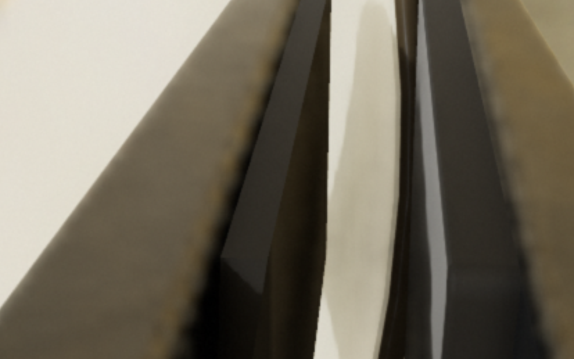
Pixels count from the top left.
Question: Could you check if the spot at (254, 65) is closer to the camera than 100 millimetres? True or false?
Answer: True.

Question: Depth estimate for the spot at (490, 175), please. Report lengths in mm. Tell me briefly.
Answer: Estimated at 50 millimetres.

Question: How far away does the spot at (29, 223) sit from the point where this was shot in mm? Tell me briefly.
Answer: Maybe 133 millimetres.

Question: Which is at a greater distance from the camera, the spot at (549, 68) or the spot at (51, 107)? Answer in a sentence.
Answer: The spot at (51, 107) sits farther back.

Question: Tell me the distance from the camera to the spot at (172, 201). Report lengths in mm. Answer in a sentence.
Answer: The spot at (172, 201) sits about 45 millimetres away.

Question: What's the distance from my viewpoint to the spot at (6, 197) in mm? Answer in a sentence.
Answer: The depth is 135 millimetres.

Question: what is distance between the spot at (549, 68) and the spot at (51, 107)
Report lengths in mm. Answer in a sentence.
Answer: The distance is about 86 millimetres.

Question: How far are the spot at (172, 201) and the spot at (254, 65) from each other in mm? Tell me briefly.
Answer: Estimated: 19 millimetres.

